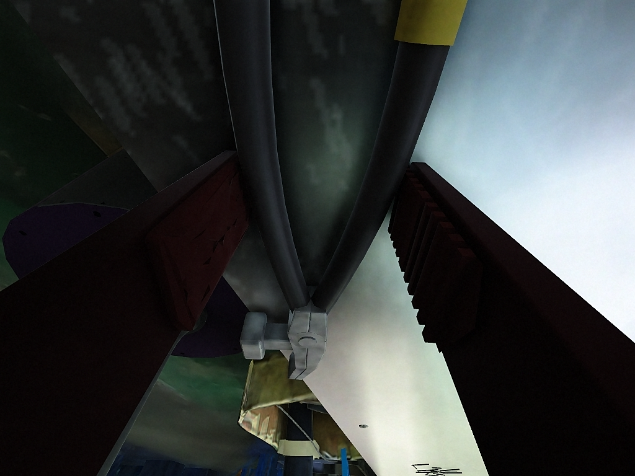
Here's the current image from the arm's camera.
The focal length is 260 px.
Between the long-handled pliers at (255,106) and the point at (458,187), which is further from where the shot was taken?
The point at (458,187).
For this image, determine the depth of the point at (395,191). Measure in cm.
6.7 centimeters.
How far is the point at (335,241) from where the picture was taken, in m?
0.094 meters.
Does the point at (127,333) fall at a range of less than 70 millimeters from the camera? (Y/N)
Y.
